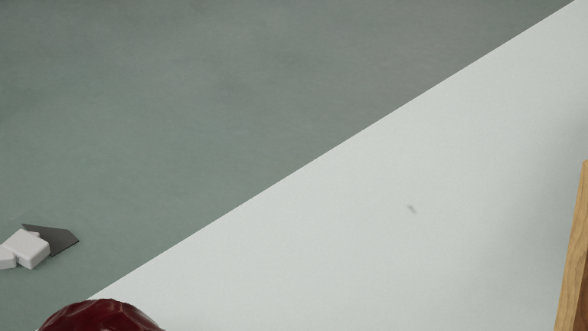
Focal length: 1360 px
> From where the camera stands, is pixel column 210, row 106 or pixel column 213, row 231 closer?
Pixel column 213, row 231
> Which one is deeper in the image, pixel column 39, row 227 or pixel column 20, row 14?
Pixel column 20, row 14
> Judging from the image, how far is pixel column 499, row 83 from pixel column 212, row 39?
4.3 ft
> Camera-to-pixel column 110, row 186 range?
6.3 ft
> How far into the scene is pixel column 212, row 39, counting from the camera?
7.1 ft
> Give the depth of pixel column 499, row 83 relative to the camera.
2.9 ft
> how far is it pixel column 20, row 14 to pixel column 210, row 106
1.3 ft
